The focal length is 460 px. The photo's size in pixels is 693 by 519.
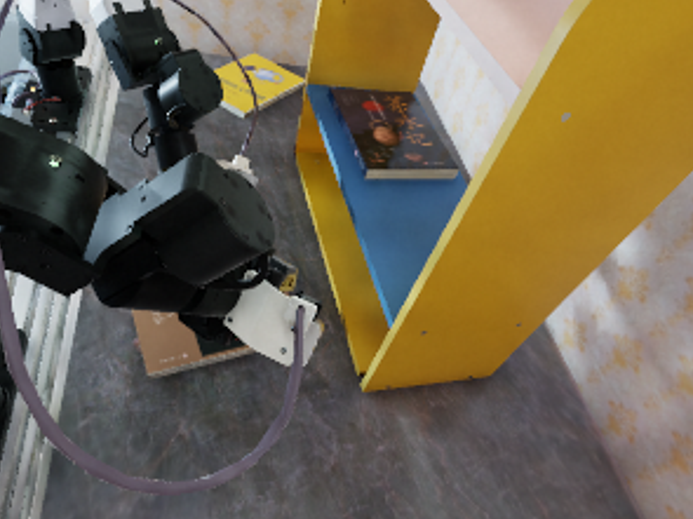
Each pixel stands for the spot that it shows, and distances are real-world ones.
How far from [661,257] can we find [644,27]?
395 millimetres

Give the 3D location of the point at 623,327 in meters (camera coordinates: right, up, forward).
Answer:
(0.377, -0.100, 0.631)

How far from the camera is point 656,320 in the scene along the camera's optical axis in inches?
23.13

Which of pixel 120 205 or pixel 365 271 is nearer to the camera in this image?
pixel 120 205

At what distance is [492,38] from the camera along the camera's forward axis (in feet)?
1.211

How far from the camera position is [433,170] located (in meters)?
0.694

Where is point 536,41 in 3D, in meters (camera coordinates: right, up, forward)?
(0.147, 0.166, 0.389)

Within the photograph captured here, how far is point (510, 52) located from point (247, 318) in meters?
0.281

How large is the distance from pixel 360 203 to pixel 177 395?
1.110 feet

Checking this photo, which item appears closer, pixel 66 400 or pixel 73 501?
pixel 73 501

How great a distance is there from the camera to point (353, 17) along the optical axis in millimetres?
751

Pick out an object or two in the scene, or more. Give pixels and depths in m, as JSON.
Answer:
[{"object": "dark book", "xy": [381, 123], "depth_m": 0.746}, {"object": "yellow shelf", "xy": [442, 282], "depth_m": 0.443}]

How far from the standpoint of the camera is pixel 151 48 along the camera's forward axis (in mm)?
598

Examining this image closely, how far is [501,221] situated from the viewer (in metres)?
0.395

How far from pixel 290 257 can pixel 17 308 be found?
36.9 cm

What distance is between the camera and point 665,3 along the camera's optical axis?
28.5cm

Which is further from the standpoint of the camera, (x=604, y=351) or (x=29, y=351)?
(x=604, y=351)

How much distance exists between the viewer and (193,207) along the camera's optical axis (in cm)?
27.0
